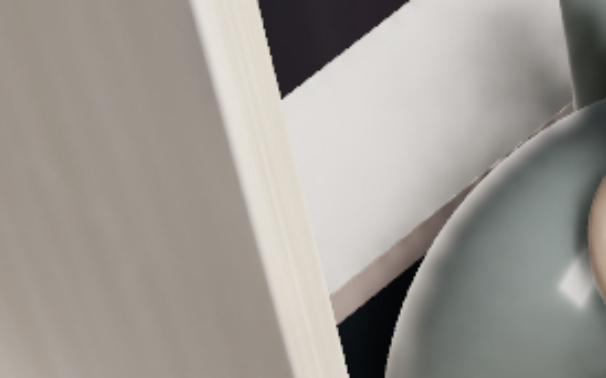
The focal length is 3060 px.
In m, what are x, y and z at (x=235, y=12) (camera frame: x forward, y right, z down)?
(0.337, -0.007, -0.019)

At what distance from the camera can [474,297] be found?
516 millimetres

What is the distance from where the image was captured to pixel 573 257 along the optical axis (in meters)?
0.505

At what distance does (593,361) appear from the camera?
495 mm

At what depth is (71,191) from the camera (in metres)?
0.432

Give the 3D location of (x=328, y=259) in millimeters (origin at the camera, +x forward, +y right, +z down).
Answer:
(607, 5, 14)

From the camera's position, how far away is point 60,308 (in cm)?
49.1

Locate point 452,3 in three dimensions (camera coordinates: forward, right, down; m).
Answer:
(0.638, 0.031, -0.039)

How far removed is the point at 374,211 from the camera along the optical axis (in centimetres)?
61.2

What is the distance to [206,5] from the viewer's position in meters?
0.332

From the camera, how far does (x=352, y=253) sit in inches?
23.92

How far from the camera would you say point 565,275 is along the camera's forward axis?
504mm
